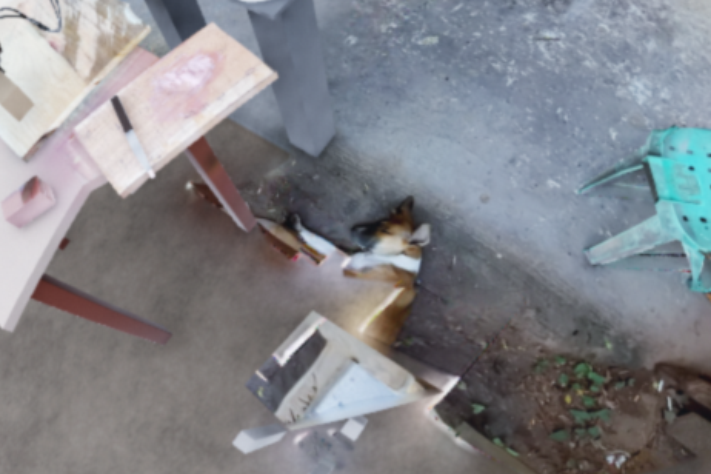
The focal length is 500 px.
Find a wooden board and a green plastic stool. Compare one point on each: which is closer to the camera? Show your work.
Wooden board: at (156, 126), depth ≈ 86.1 cm
Green plastic stool: at (705, 165), depth ≈ 118.7 cm
Depths: 86.1 < 118.7
Closer to the camera: wooden board
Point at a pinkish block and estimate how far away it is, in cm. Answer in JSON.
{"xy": [16, 202], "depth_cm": 79.2}
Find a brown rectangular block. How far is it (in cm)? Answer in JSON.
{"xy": [11, 102], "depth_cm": 82.3}
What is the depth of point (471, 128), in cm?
167.7
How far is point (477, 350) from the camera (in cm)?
142.6
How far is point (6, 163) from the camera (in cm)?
89.5
